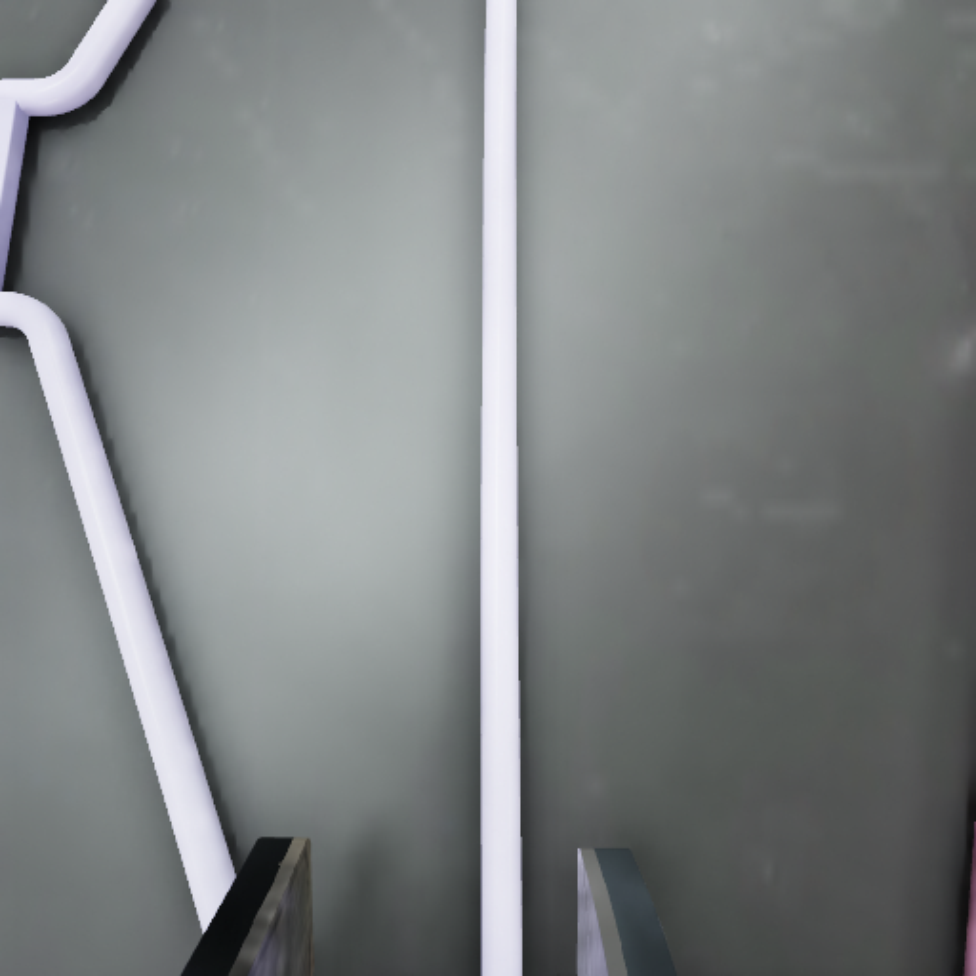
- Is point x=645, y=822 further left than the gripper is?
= no
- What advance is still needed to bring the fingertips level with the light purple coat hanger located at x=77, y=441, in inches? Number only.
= 1.4
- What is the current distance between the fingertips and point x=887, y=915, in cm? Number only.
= 8.1
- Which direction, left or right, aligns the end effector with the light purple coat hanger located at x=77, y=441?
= left
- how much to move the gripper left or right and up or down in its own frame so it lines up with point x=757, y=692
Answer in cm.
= right: 5.6; up: 1.8
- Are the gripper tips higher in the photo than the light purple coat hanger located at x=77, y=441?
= no
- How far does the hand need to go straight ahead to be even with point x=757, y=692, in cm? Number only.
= 3.0
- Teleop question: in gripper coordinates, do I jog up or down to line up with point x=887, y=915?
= down
